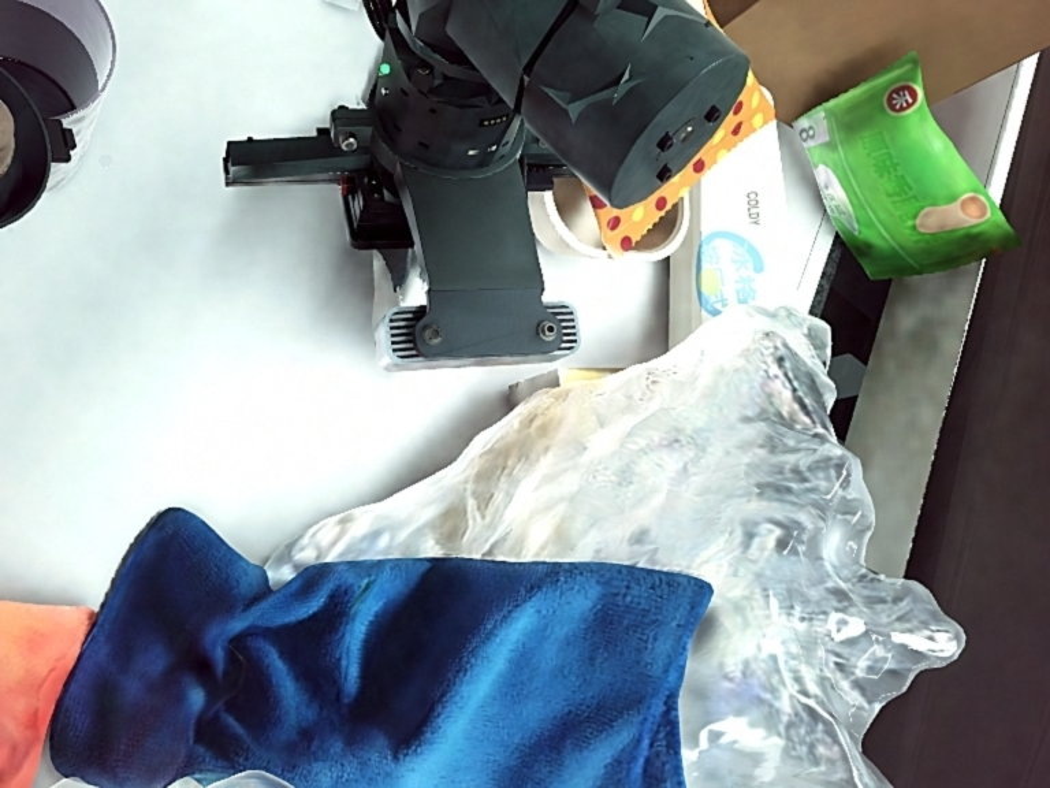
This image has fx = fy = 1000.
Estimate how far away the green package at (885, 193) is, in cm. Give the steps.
Real size ≈ 10.7 cm
Endpoints: (834, 222), (958, 153)
Size in pixels = √((958 − 834)² + (222 − 153)²) = 142 px
Distance = focal length × real size / size in pixels = 1000 × 10.7 / 142 = 75.4 cm
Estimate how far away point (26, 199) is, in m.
0.315
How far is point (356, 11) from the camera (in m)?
0.605
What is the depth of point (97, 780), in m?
0.455
